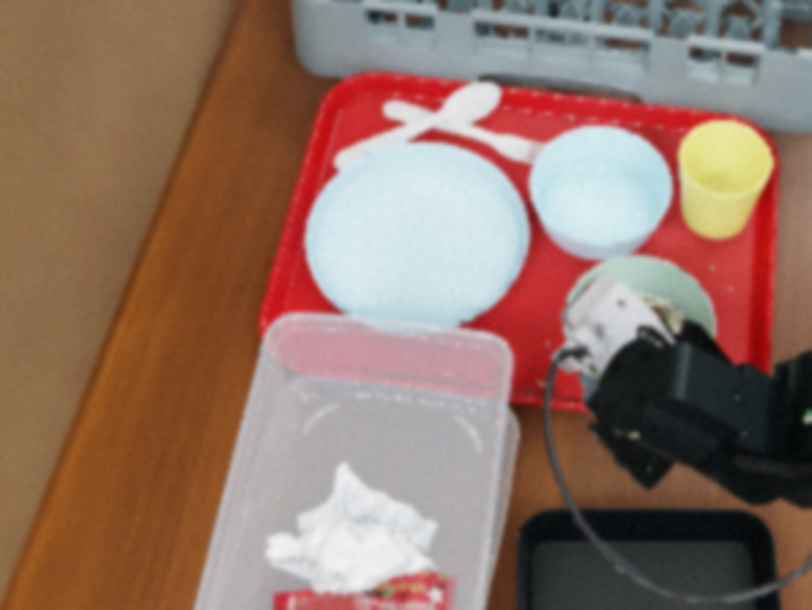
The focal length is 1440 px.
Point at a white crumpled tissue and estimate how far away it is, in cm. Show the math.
Position in the image: (326, 553)
Edge pixels: (328, 590), (390, 497)
Size in the image = √((390 − 328)² + (590 − 497)²) = 112 px
Physical size ≈ 8.1 cm
Depth = focal length × physical size ÷ size in the image = 1440 × 8.1 ÷ 112 = 104.1 cm
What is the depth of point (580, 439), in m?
1.120
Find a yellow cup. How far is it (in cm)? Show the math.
Position in the image: (712, 201)
Edge pixels: (724, 120), (724, 237)
Size in the image = 237 − 120 = 117 px
Physical size ≈ 9.9 cm
Depth = focal length × physical size ÷ size in the image = 1440 × 9.9 ÷ 117 = 121.8 cm
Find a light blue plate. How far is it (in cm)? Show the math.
Position in the image: (436, 258)
Edge pixels: (309, 218), (527, 244)
Size in the image = √((527 − 309)² + (244 − 218)²) = 220 px
Physical size ≈ 18.5 cm
Depth = focal length × physical size ÷ size in the image = 1440 × 18.5 ÷ 220 = 121.1 cm
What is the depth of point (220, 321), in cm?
117.2
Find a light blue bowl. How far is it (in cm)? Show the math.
Position in the image: (608, 181)
Edge pixels: (530, 192), (671, 192)
Size in the image = 671 − 530 = 141 px
Physical size ≈ 11.9 cm
Depth = focal length × physical size ÷ size in the image = 1440 × 11.9 ÷ 141 = 121.5 cm
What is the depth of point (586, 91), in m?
1.322
